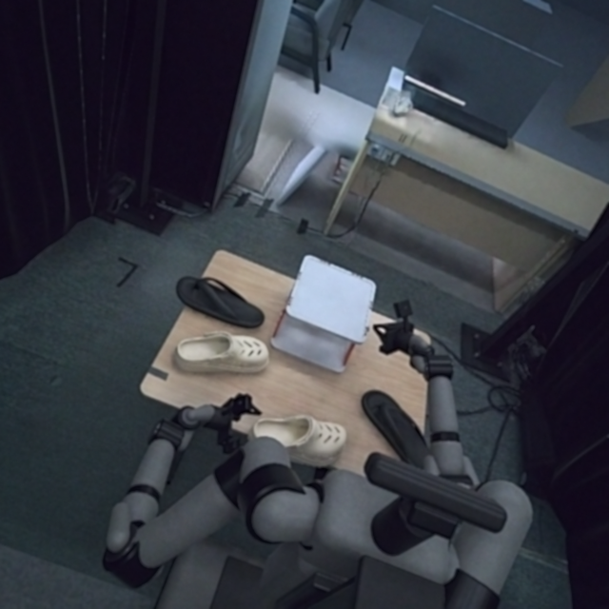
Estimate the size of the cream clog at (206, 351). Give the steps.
Actual size ≈ 25.6 cm
Edges: (174, 351), (268, 353)
Apparent size = √((268 − 174)² + (353 − 351)²) = 94 px
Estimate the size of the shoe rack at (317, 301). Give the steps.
Actual size ≈ 31.0 cm
Edges: (308, 363), (345, 270)
Apparent size = √((345 − 308)² + (363 − 270)²) = 100 px
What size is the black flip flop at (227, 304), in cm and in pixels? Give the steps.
Actual size ≈ 28.7 cm
Edges: (177, 282), (264, 320)
Apparent size = √((264 − 177)² + (320 − 282)²) = 95 px
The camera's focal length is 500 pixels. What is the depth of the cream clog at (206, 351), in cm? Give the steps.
Distance = focal length × actual size / apparent size = 500 × 25.6 / 94 = 136.2 cm
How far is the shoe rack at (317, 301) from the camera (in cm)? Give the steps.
Distance = focal length × actual size / apparent size = 500 × 31.0 / 100 = 155.0 cm
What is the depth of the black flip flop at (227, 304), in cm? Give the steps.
Distance = focal length × actual size / apparent size = 500 × 28.7 / 95 = 151.1 cm
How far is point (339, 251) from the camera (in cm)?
284.6
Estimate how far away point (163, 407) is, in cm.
193.1
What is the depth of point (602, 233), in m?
2.07
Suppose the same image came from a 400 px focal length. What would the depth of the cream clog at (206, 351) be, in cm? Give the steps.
Distance = focal length × actual size / apparent size = 400 × 25.6 / 94 = 108.9 cm
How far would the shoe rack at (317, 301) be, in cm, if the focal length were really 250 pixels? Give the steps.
Distance = focal length × actual size / apparent size = 250 × 31.0 / 100 = 77.5 cm
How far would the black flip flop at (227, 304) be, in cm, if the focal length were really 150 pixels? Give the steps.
Distance = focal length × actual size / apparent size = 150 × 28.7 / 95 = 45.3 cm
